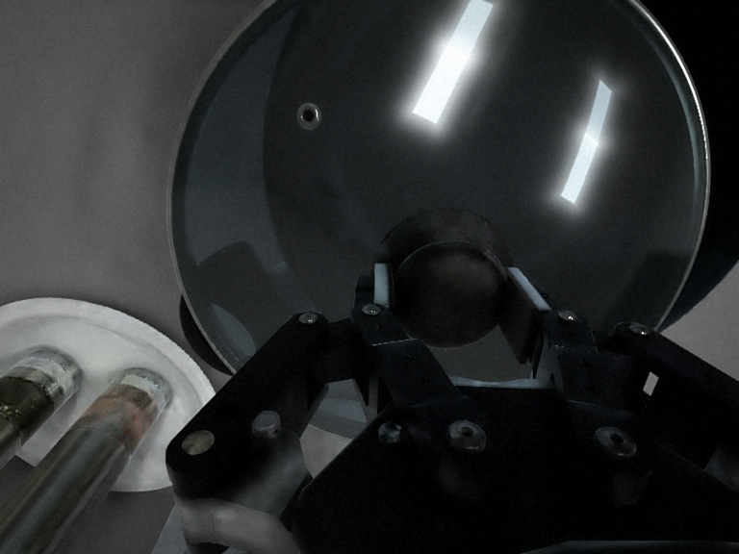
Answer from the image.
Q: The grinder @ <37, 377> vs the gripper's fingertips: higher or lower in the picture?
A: Lower
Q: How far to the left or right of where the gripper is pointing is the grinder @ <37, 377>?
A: Left 30.8 centimeters
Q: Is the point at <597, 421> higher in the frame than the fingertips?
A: No
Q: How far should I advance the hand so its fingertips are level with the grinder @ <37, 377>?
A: ~11.1 centimeters
